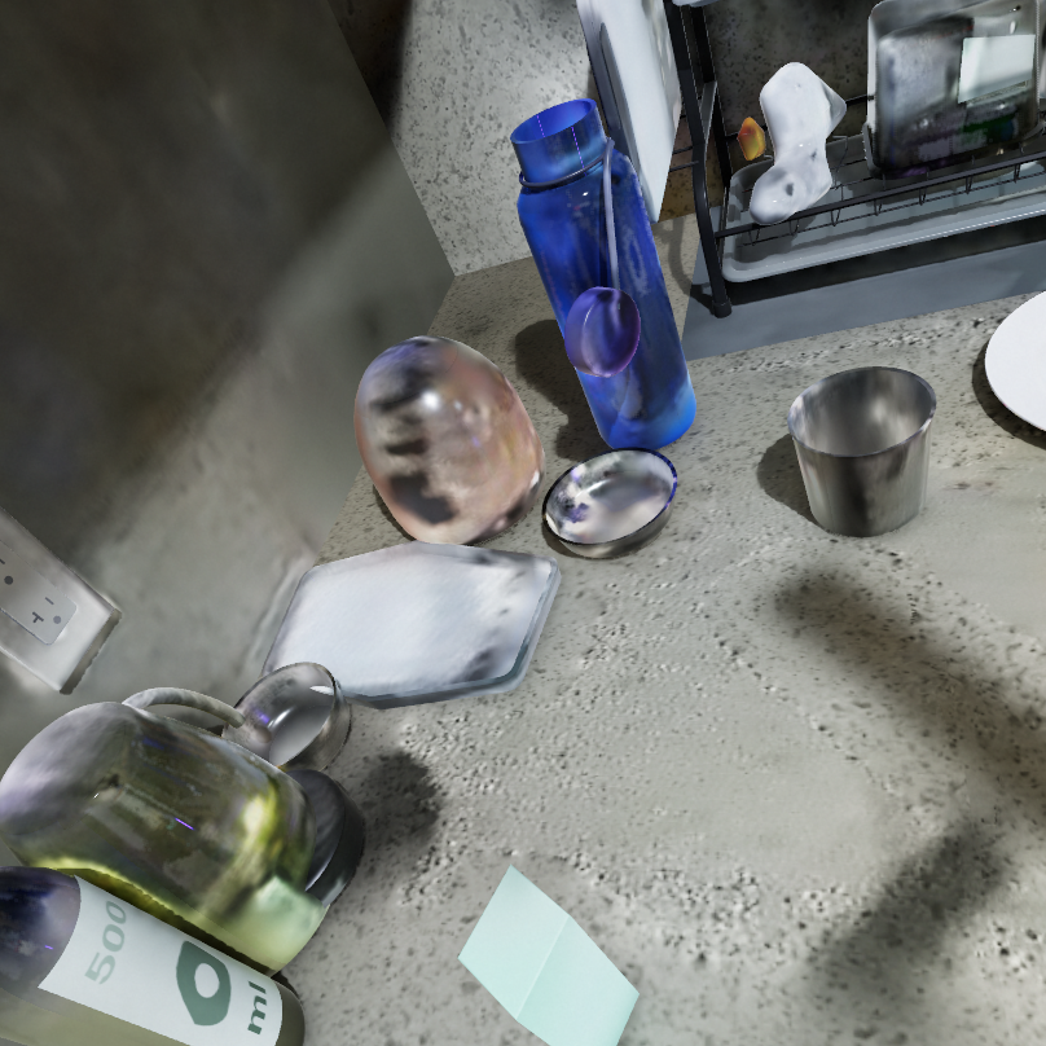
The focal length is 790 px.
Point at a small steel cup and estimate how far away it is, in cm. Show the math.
Position in the image: (877, 487)
Edges: (862, 367), (862, 536)
Span in pixels = 536 - 367 = 169 px
Physical span ~ 11.9 cm
Depth = focal length * physical span / span in pixels = 790 * 11.9 / 169 = 55.6 cm
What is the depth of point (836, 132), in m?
0.899
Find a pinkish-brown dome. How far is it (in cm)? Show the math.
Position in the image: (483, 473)
Edges: (393, 344), (498, 535)
Span in pixels = sqrt((498 - 393)**2 + (535 - 344)**2) = 218 px
Physical span ~ 17.8 cm
Depth = focal length * physical span / span in pixels = 790 * 17.8 / 218 = 64.5 cm
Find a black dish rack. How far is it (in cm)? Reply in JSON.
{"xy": [985, 194], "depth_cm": 73.5}
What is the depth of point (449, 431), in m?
0.624
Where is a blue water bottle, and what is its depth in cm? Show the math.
Position in the image: (638, 386)
Edges: (546, 292), (660, 262)
Span in pixels = sqrt((660 - 546)**2 + (292 - 262)**2) = 118 px
Physical span ~ 9.1 cm
Depth = focal length * physical span / span in pixels = 790 * 9.1 / 118 = 60.9 cm
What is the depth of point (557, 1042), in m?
0.347
